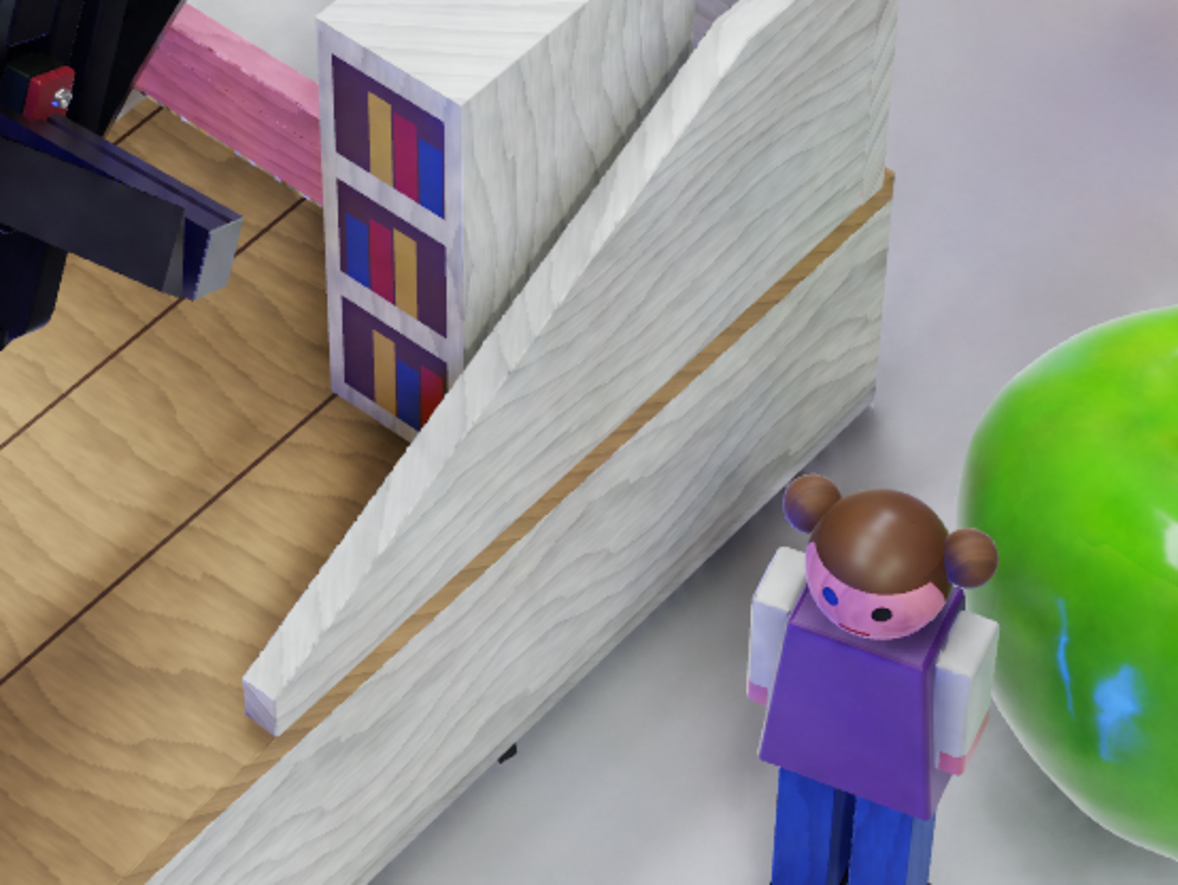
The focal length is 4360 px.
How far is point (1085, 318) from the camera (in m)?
0.715
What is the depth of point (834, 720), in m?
0.592
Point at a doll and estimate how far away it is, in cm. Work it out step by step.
Position in the image: (834, 618)
Edge pixels: (746, 676), (990, 691)
Span in the image = sqrt((990 - 746)^2 + (691 - 676)^2) = 244 px
Physical span: about 3.4 cm
Depth = focal length * physical span / span in the image = 4360 * 3.4 / 244 = 60.8 cm
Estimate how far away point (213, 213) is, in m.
0.506
